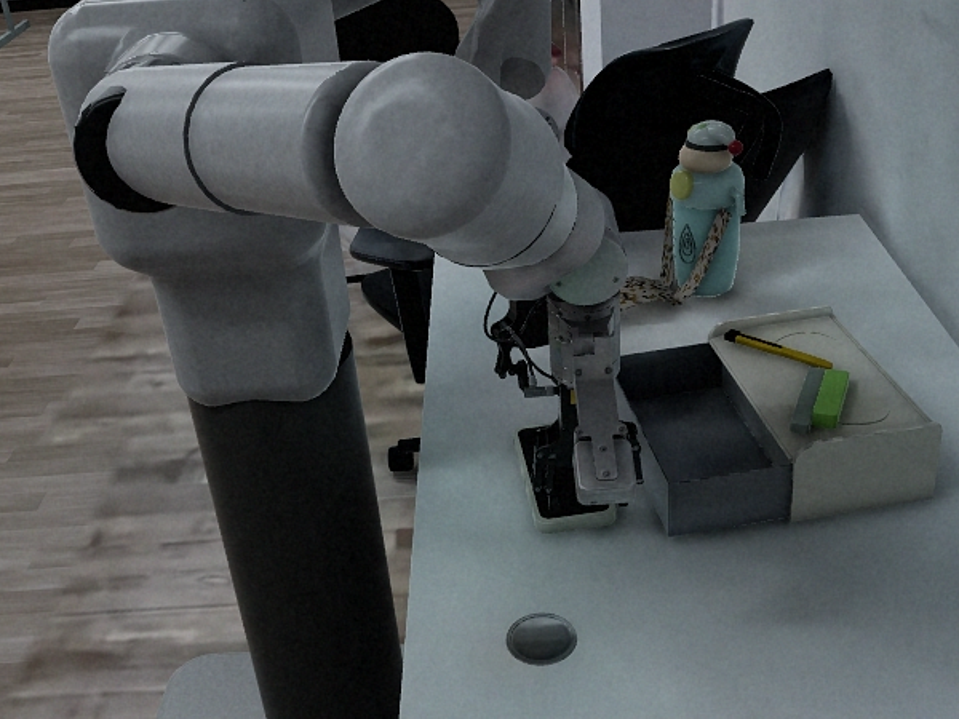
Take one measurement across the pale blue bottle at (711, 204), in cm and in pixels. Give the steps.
Actual size ~ 21.9 cm
Edge pixels: (670, 301), (739, 140)
Apparent size = sqrt((739 - 670)**2 + (301 - 140)**2) = 175 px
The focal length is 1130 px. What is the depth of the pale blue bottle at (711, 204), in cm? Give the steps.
Distance from the camera = focal length * actual size / apparent size = 1130 * 21.9 / 175 = 141.4 cm
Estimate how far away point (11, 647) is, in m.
2.058
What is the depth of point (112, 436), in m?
2.649
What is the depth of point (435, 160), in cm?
50.6
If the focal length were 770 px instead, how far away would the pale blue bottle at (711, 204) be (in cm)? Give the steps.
Distance from the camera = focal length * actual size / apparent size = 770 * 21.9 / 175 = 96.4 cm
